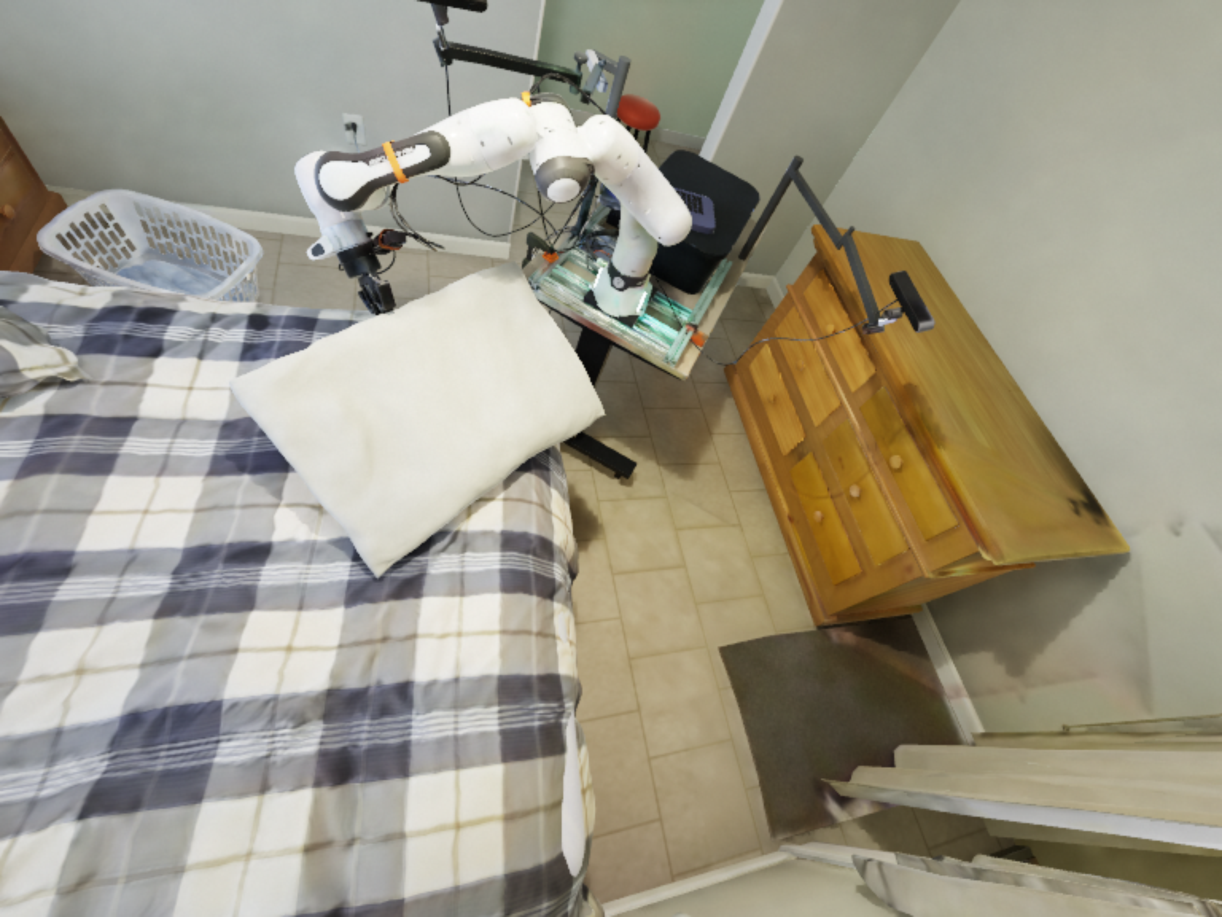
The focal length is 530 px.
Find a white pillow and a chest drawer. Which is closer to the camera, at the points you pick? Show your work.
White pillow: pixel (447, 371), depth ≈ 119.7 cm
Chest drawer: pixel (909, 459), depth ≈ 167.2 cm
Depths: 119.7 < 167.2
Closer to the camera: white pillow
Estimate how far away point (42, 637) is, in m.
0.871
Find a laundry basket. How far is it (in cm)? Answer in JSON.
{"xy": [59, 252], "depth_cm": 174.0}
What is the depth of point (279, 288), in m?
2.217
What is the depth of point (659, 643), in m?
1.892
